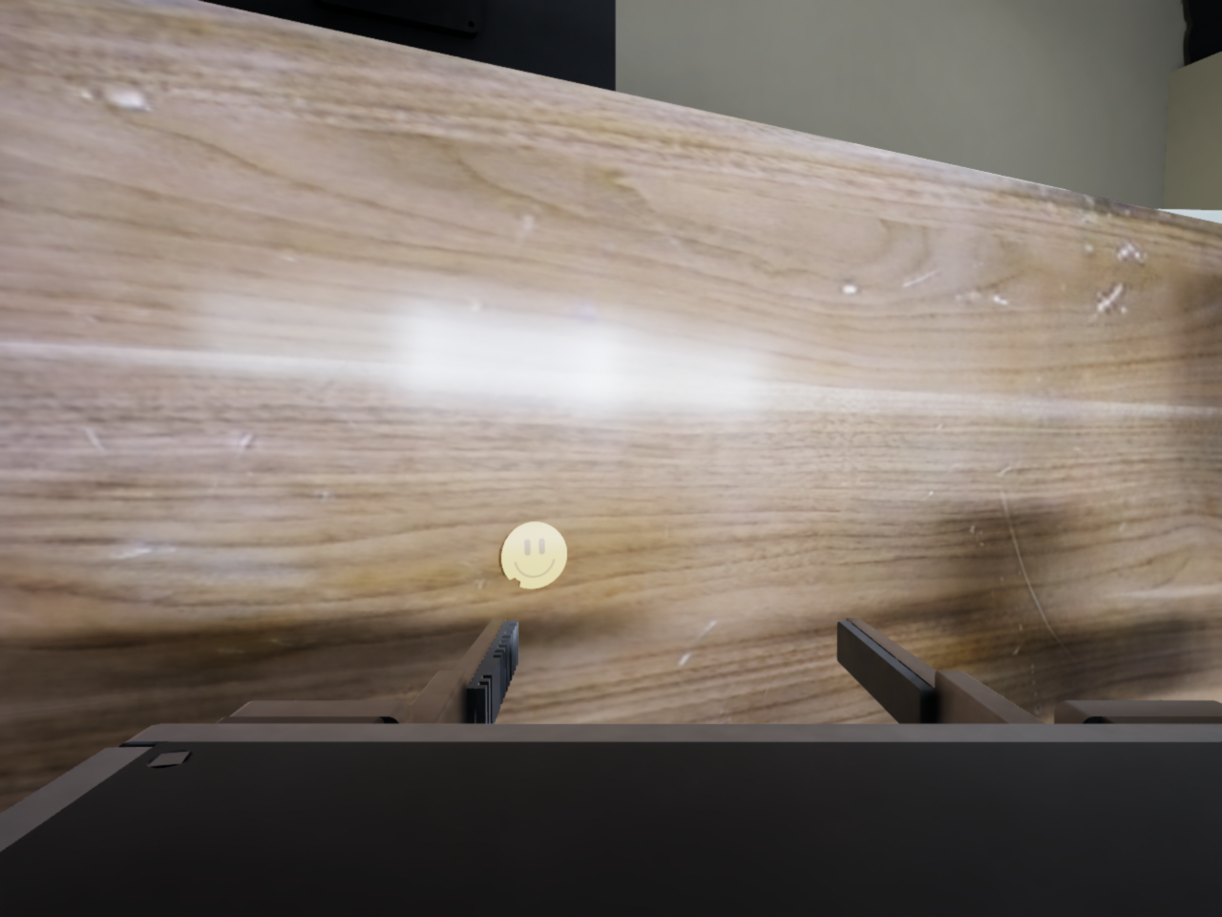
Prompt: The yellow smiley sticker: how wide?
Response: 0.025 m

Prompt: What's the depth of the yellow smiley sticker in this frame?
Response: 0.264 m

